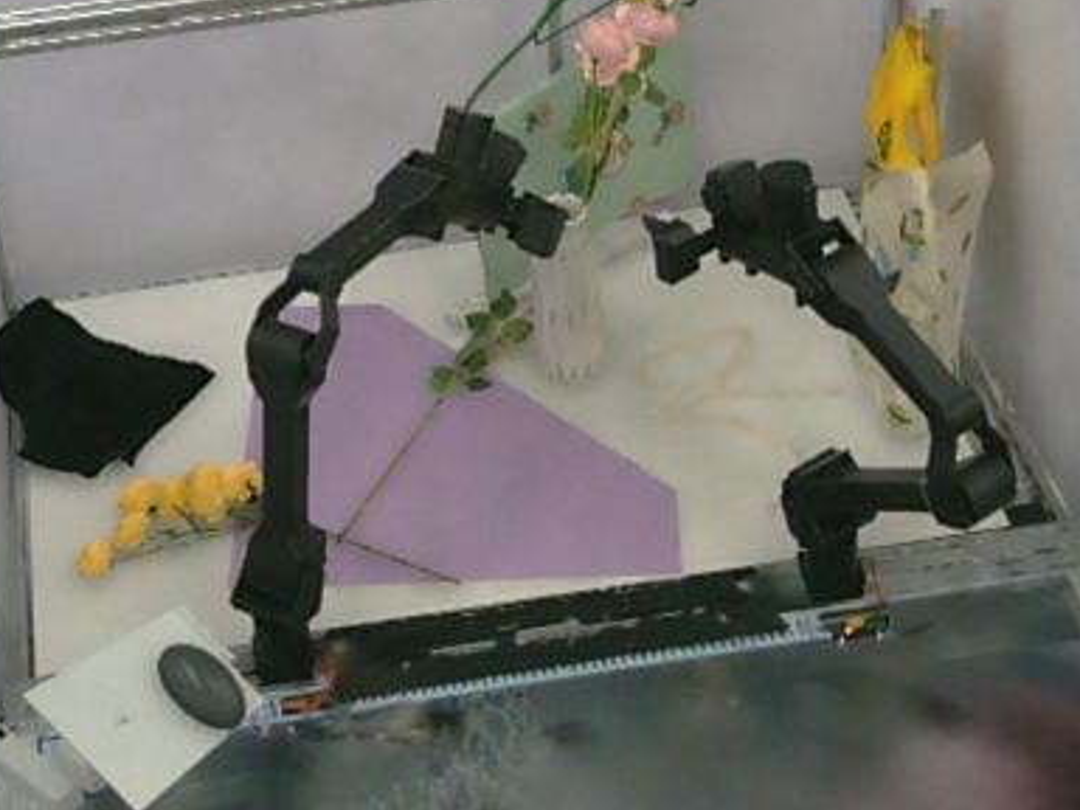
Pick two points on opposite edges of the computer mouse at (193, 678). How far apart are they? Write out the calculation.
Physical span: about 9.7 cm
Edges: (164, 649), (240, 725)
Apparent span = sqrt((240 - 164)^2 + (725 - 649)^2) = 107 px
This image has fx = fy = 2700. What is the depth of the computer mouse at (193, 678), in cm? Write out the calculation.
Distance from the camera = focal length * physical span / apparent span = 2700 * 9.7 / 107 = 244.8 cm
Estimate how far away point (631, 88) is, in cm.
311.1
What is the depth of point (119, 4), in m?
2.207
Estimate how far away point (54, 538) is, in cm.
315.8
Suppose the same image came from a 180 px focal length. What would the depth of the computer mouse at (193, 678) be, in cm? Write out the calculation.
Distance from the camera = focal length * physical span / apparent span = 180 * 9.7 / 107 = 16.3 cm
